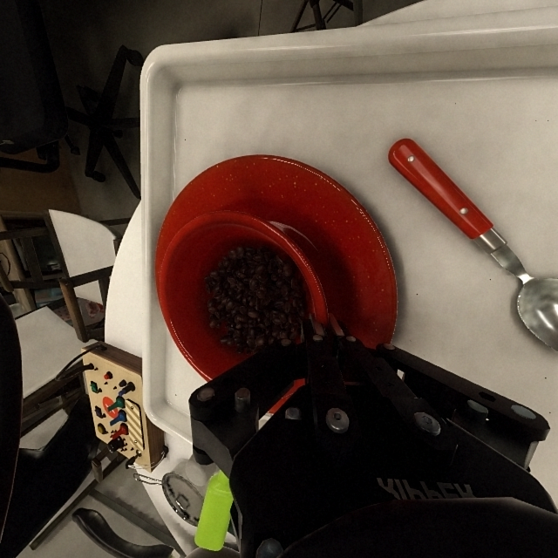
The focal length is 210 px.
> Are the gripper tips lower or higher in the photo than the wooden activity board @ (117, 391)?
In the photo, the gripper tips appear higher than the wooden activity board @ (117, 391).
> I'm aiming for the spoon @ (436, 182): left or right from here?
Pretty sure it's right.
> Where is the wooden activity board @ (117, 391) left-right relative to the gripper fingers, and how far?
Just about 296 millimeters left.
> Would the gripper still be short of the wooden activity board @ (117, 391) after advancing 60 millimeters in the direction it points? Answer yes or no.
yes
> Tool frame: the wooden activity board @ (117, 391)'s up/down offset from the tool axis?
Nudge it 184 millimeters down.
